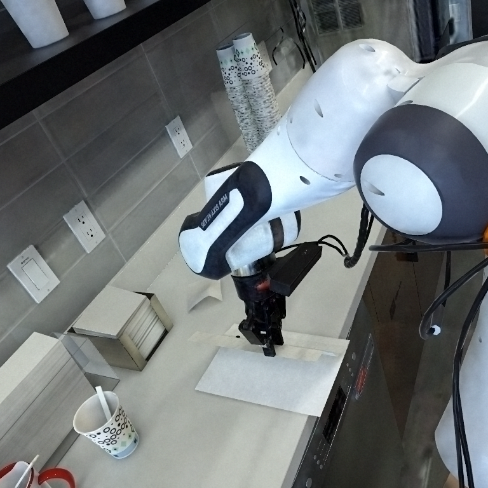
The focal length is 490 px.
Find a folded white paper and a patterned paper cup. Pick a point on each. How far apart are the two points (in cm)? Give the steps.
Folded white paper: pixel (300, 370), depth ≈ 98.5 cm
Patterned paper cup: pixel (119, 428), depth ≈ 89.5 cm
Offset in the image plane ≈ 34.4 cm
Depth offset = 98.5 - 89.5 = 9.0 cm
Straight-line distance = √(offset in the image plane² + depth offset²) = √(34.4² + 9.0²) = 35.6 cm
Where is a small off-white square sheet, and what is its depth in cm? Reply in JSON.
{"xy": [210, 289], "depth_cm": 123.3}
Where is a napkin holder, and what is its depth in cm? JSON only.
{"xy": [109, 350], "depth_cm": 109.4}
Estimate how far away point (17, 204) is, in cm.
102.0
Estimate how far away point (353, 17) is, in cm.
215.6
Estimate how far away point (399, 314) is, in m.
1.55
